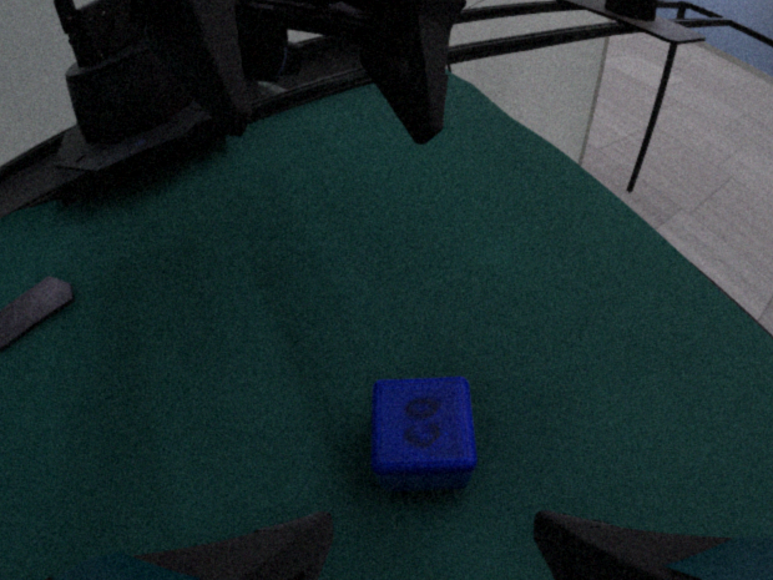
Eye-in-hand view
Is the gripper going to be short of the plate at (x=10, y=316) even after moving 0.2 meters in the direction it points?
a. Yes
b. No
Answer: b.
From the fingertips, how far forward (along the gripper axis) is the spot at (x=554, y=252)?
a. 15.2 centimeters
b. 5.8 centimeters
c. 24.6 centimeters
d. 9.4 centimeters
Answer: a.
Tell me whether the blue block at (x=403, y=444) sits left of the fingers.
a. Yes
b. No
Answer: a.
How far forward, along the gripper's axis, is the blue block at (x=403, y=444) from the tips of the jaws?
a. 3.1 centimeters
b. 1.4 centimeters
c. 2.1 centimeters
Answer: a.
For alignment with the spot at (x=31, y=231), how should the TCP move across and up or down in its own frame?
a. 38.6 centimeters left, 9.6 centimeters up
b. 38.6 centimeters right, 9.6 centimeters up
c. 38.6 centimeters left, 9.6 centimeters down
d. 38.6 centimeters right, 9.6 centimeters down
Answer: a.
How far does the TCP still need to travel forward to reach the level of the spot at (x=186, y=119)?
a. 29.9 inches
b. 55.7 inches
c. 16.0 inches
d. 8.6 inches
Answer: d.
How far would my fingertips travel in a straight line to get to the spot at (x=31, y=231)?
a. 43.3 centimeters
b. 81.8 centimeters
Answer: a.
